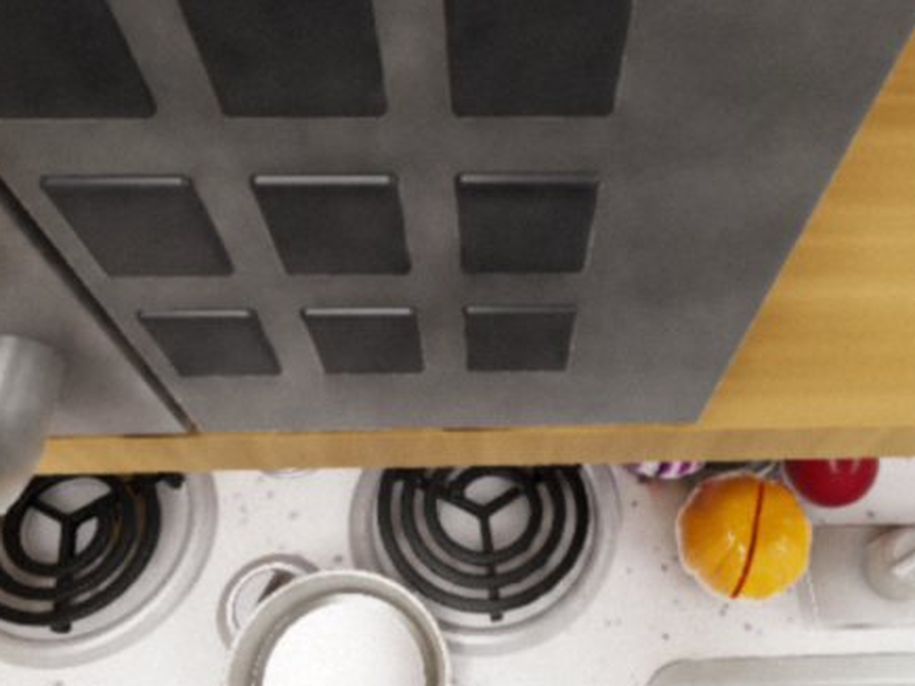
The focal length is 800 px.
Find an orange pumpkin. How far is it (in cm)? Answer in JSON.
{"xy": [743, 529], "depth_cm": 36.7}
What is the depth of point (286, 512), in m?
0.42
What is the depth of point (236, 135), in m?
0.07
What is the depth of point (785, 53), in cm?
6.3
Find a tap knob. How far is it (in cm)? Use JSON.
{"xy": [913, 567], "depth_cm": 35.9}
